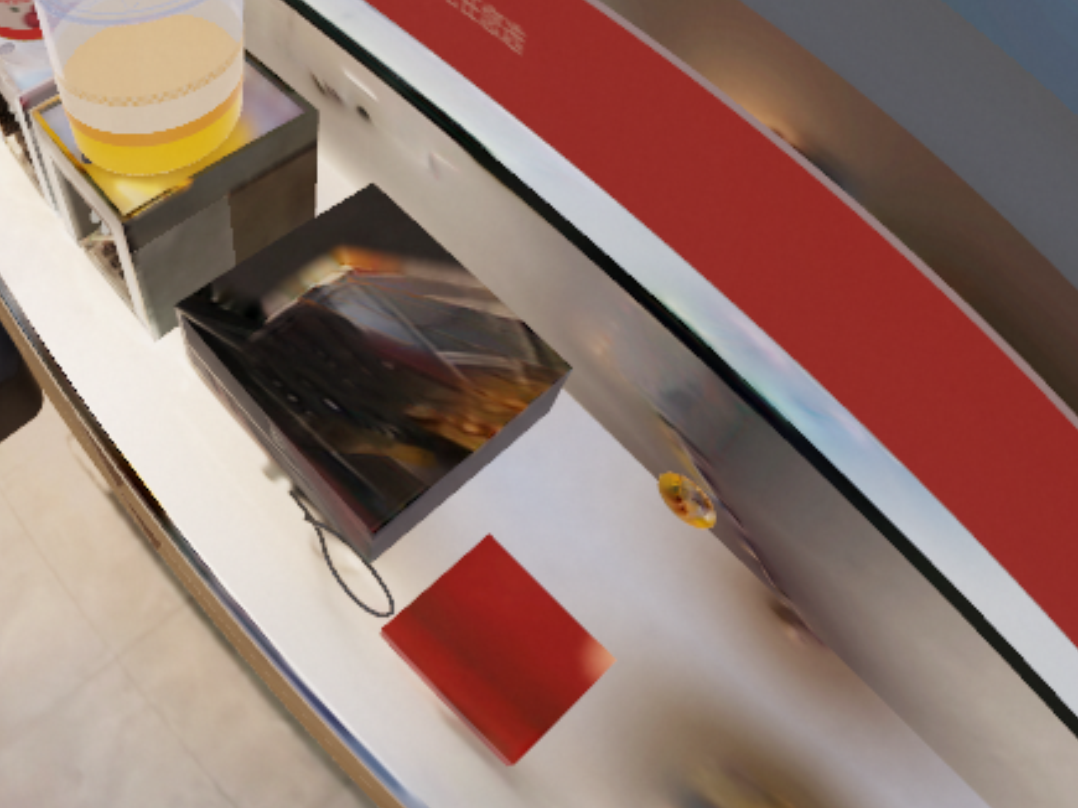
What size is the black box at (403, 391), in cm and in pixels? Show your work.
Physical span ~ 46.8 cm
Edge pixels: (275, 241), (475, 475)
Span in the image = sqrt((475 - 275)**2 + (475 - 241)**2) = 308 px
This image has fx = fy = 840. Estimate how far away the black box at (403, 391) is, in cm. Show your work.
Distance from the camera = focal length * physical span / span in the image = 840 * 46.8 / 308 = 127.6 cm
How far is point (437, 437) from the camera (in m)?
1.138
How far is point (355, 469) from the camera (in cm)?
109.3
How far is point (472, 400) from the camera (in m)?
1.175
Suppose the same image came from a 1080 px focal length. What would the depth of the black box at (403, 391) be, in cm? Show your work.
Distance from the camera = focal length * physical span / span in the image = 1080 * 46.8 / 308 = 164.1 cm
